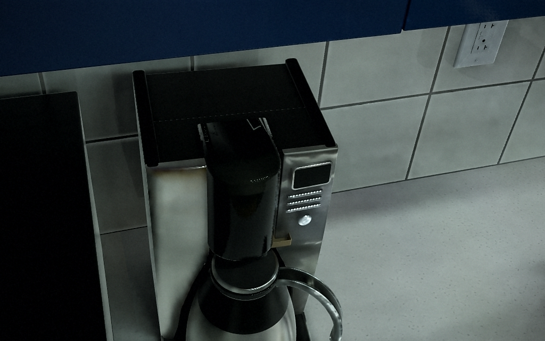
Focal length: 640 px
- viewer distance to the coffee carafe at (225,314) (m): 0.766
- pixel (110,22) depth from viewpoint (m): 0.412
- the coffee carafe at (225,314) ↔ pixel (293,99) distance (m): 0.273
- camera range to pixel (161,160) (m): 0.678
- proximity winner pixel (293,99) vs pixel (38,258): pixel (38,258)
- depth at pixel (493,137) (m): 1.197
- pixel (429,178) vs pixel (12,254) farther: pixel (429,178)
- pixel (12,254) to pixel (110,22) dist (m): 0.299
